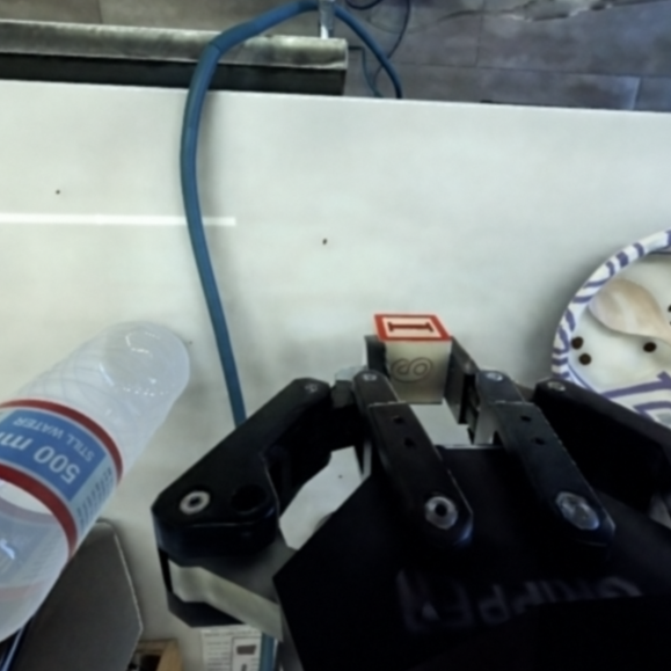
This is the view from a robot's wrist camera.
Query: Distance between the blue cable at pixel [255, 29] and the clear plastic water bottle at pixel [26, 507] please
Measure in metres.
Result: roughly 0.267 metres
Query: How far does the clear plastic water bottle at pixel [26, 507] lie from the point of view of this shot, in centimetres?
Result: Roughly 13.8 centimetres.
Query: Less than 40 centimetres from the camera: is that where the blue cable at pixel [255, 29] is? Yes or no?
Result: Yes.
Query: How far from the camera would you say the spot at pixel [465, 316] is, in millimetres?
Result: The camera is 261 millimetres from the spot at pixel [465, 316].
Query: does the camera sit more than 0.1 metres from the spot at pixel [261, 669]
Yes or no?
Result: Yes.
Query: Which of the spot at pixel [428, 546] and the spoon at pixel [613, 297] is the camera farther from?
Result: The spoon at pixel [613, 297] is the more distant one.
